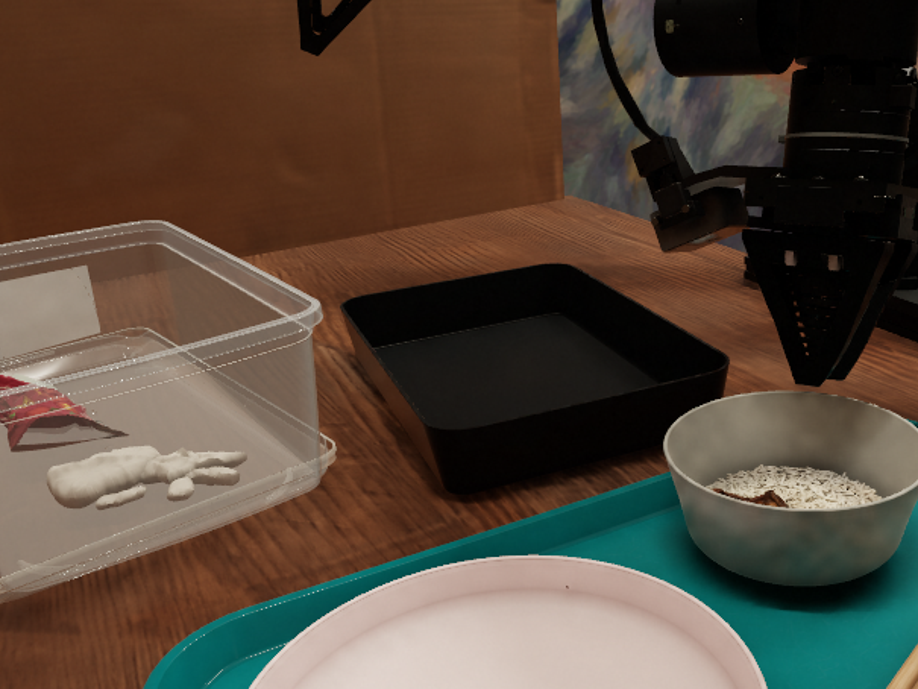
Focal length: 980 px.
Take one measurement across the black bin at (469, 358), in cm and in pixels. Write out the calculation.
Actual size ≈ 19.3 cm
Edges: (387, 402), (682, 328)
Size in pixels = √((682 − 387)² + (402 − 328)²) = 304 px
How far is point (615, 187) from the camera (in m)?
1.265
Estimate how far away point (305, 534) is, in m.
0.503
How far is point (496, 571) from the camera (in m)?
0.418
